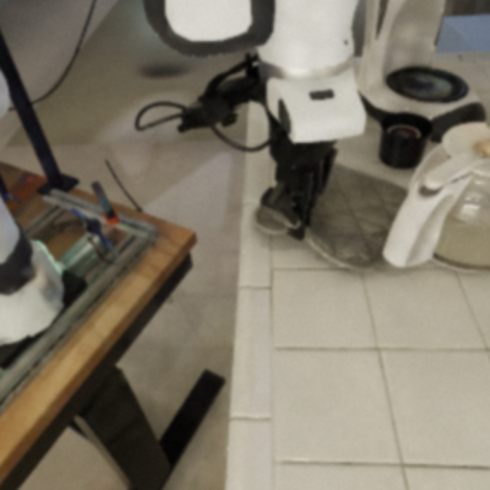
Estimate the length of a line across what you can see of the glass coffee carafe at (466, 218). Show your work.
Actual span ≈ 17.4 cm
Opposite edges: (462, 271), (474, 122)
Span in pixels = sqrt((474 - 462)^2 + (271 - 122)^2) = 149 px
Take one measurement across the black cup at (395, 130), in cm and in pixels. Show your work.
Actual span ≈ 9.2 cm
Opposite edges: (388, 166), (399, 111)
Span in pixels = sqrt((399 - 388)^2 + (166 - 111)^2) = 56 px
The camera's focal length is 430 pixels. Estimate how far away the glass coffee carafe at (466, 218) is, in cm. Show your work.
Depth = focal length * actual span / span in pixels = 430 * 17.4 / 149 = 50.2 cm
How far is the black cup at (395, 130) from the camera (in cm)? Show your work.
Depth = focal length * actual span / span in pixels = 430 * 9.2 / 56 = 70.6 cm
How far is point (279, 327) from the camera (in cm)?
48.6
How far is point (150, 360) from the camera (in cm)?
147.5
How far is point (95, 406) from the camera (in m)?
0.74
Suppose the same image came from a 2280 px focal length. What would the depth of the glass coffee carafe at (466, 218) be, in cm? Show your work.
Depth = focal length * actual span / span in pixels = 2280 * 17.4 / 149 = 266.3 cm
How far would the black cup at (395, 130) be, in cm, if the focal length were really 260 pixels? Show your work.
Depth = focal length * actual span / span in pixels = 260 * 9.2 / 56 = 42.7 cm
